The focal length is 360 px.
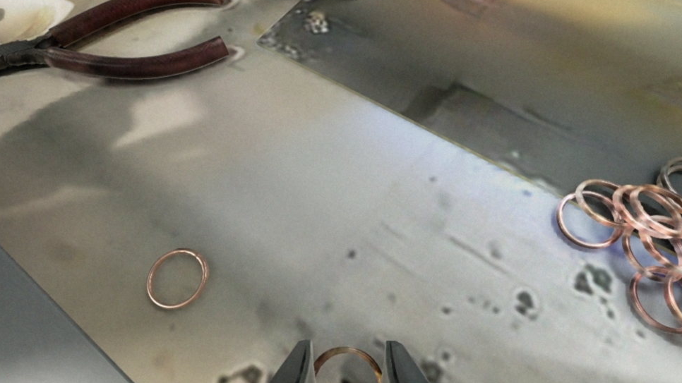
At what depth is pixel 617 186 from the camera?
0.126 metres

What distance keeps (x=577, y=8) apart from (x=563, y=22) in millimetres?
12

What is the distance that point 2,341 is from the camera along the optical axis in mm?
114

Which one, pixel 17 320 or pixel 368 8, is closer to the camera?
pixel 17 320

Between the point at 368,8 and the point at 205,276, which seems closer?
the point at 205,276

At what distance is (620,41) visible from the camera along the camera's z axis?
16.2cm

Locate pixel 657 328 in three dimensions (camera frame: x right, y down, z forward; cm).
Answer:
(9.6, 4.2, 11.0)

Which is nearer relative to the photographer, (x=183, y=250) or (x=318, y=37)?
(x=183, y=250)

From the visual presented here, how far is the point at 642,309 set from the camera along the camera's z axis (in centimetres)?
11.2

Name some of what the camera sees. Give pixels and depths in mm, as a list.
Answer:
- red handled pliers (157, 65): 154 mm
- copper ring (346, 349): 97 mm

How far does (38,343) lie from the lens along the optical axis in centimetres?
11.3

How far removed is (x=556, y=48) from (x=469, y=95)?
4.9 centimetres

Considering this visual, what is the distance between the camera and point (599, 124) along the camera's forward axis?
143 millimetres

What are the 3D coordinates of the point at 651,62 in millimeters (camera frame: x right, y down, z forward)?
(133, -55, 156)

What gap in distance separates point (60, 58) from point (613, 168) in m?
0.232

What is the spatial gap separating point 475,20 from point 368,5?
0.052 metres

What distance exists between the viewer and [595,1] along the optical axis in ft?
0.570

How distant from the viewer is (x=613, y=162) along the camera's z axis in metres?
0.135
